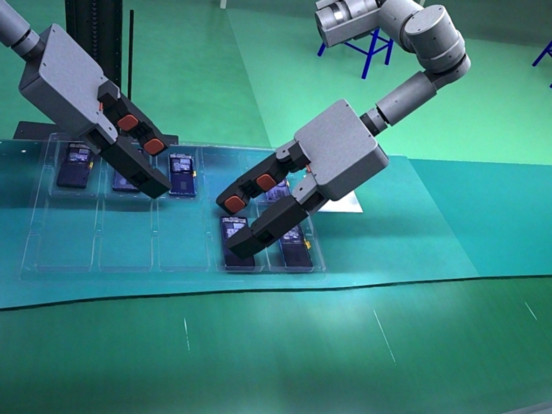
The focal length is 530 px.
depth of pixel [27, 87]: 75.5 centimeters
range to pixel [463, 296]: 99.0 centimeters
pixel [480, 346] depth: 90.8 centimeters
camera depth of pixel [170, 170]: 105.4 centimeters
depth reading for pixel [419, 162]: 128.8 centimeters
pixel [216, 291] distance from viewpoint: 87.5 centimeters
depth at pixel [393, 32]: 91.0 centimeters
